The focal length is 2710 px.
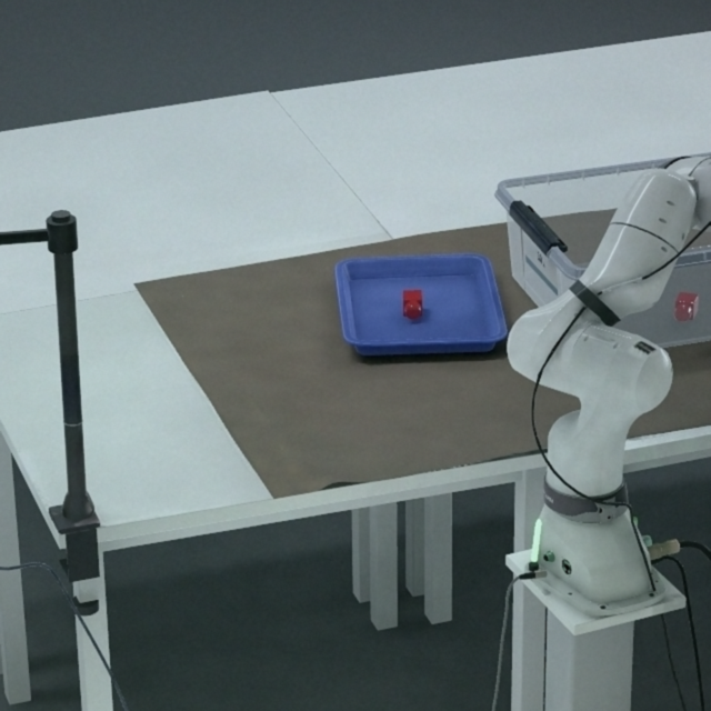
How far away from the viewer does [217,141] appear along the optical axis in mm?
5200

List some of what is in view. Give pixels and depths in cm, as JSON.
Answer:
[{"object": "red block", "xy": [411, 302], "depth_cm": 447.2}, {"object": "blue tray", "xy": [376, 309], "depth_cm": 452.2}]

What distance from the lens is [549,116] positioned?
208.29 inches

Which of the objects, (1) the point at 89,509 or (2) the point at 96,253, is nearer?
(1) the point at 89,509

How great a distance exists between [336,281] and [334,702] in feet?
2.521

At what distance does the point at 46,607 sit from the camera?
5.115 m

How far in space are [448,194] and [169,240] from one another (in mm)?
531

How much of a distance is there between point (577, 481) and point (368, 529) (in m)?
1.191

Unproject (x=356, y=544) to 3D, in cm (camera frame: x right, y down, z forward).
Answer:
(0.1, 35.5, 507.1)

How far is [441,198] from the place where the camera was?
4946mm

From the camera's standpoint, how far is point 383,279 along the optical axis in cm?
462.7

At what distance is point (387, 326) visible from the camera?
4.464m

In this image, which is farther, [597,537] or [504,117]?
[504,117]

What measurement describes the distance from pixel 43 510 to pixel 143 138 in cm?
140.7

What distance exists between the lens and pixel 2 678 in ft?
16.091

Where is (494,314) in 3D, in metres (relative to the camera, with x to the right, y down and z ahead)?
(0.229, -0.066, 4.436)

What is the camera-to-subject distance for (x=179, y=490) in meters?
4.001

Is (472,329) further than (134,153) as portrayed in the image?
No
